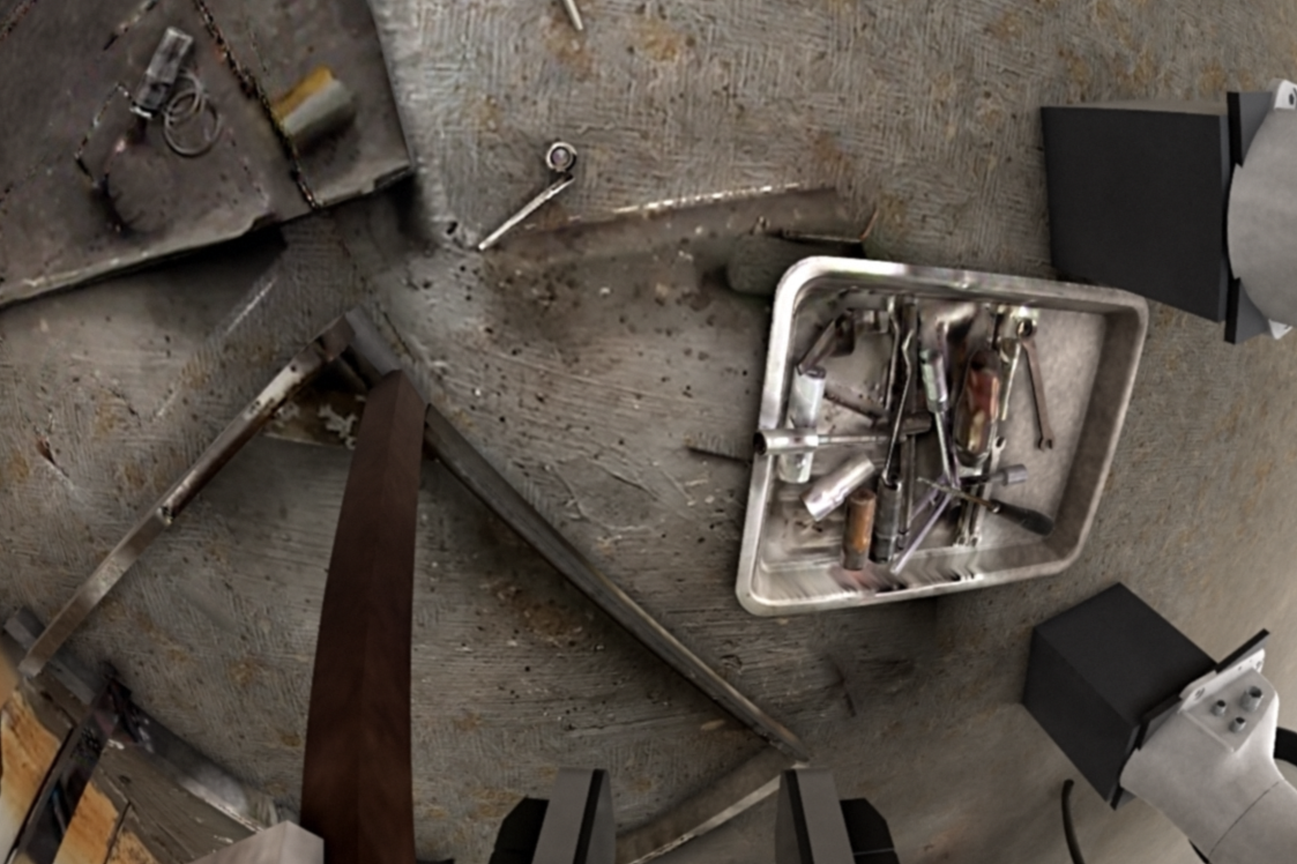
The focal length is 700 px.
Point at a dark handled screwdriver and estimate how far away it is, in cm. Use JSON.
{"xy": [1021, 516], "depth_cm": 61.3}
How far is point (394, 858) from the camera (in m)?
0.163
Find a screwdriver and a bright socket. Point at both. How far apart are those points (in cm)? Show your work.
Screwdriver: at (973, 446), depth ≈ 55.3 cm
Bright socket: at (851, 476), depth ≈ 54.4 cm
Difference across the image ≈ 10.9 cm
Depth difference = 55.3 - 54.4 = 0.9 cm
Distance = √(difference across the image² + depth difference²) = √(10.9² + 0.9²) = 10.9 cm
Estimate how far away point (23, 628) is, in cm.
40.7
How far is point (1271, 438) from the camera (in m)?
0.751
